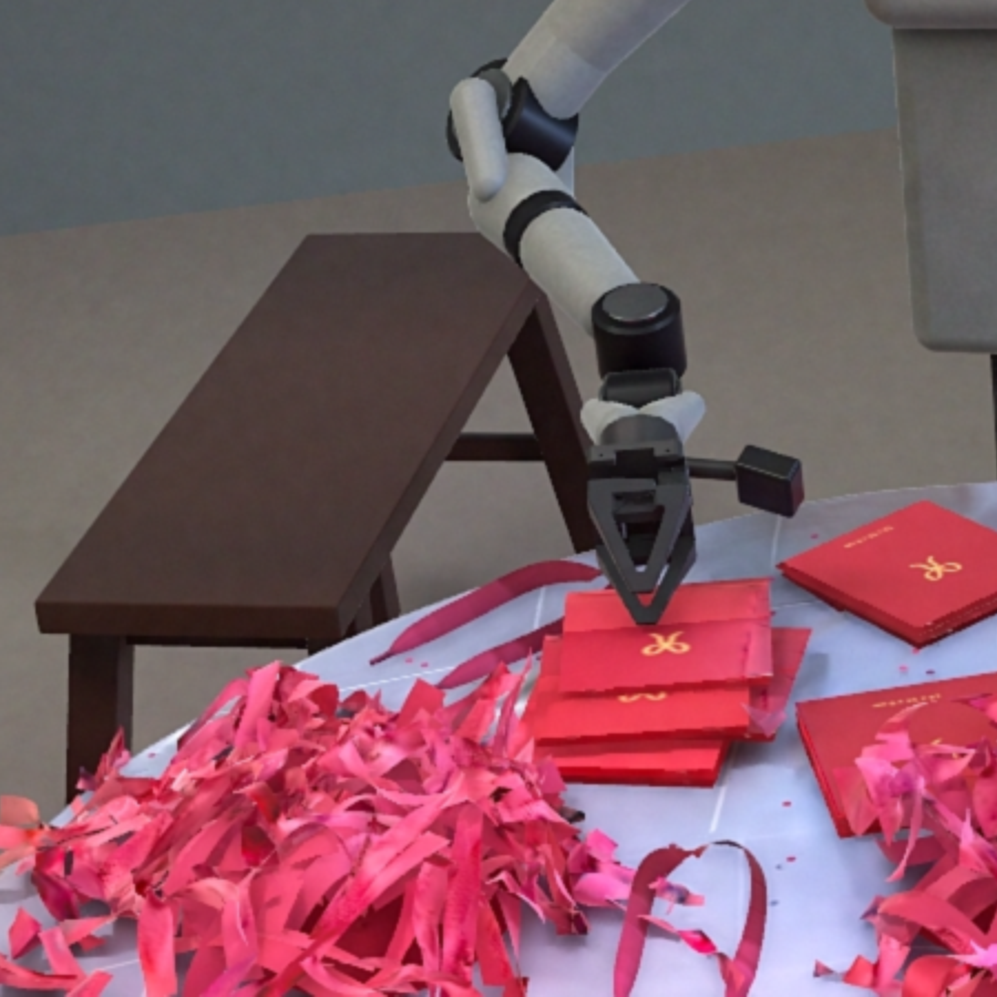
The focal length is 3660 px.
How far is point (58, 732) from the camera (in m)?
4.23
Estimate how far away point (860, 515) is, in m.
2.64
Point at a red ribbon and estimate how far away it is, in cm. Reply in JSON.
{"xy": [406, 643], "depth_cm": 253.7}
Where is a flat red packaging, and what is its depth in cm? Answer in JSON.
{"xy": [732, 625], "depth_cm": 243.6}
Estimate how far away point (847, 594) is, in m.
2.51
